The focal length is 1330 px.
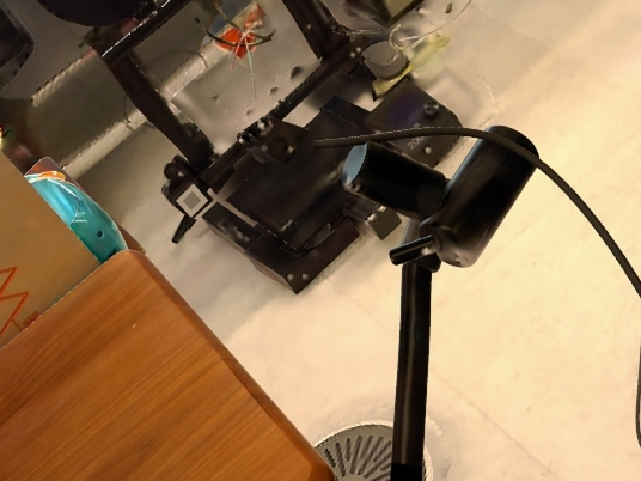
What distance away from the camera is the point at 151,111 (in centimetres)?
203.0

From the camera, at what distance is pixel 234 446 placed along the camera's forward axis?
83.9 cm

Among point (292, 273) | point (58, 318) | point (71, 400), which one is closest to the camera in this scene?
point (71, 400)

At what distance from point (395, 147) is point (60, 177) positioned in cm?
98.7

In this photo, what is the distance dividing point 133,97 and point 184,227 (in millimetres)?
229

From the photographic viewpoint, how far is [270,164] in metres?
2.251

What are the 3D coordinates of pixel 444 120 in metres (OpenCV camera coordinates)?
(0.201, -0.195, 2.158)

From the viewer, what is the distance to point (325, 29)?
84.40 inches

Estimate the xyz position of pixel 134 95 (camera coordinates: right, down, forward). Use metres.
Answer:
(-0.280, -0.219, 2.006)

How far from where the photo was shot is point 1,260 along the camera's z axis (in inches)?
41.09

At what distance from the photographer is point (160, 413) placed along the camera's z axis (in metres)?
0.896

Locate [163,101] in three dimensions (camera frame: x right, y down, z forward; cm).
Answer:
(-24.0, -21.3, 203.5)

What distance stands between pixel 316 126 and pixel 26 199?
49.46 inches

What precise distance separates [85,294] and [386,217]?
105.5cm

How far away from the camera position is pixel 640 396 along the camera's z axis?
65.14 inches

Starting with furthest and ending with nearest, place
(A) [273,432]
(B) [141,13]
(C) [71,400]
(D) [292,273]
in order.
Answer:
(D) [292,273] → (B) [141,13] → (C) [71,400] → (A) [273,432]

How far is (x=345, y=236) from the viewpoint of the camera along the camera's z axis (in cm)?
213.4

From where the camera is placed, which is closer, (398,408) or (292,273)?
(398,408)

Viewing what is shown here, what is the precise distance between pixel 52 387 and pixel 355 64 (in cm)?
127.9

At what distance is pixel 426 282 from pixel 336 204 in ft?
4.776

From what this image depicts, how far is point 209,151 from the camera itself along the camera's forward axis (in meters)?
2.107

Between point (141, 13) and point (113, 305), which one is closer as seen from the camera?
point (113, 305)

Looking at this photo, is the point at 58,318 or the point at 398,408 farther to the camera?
the point at 58,318
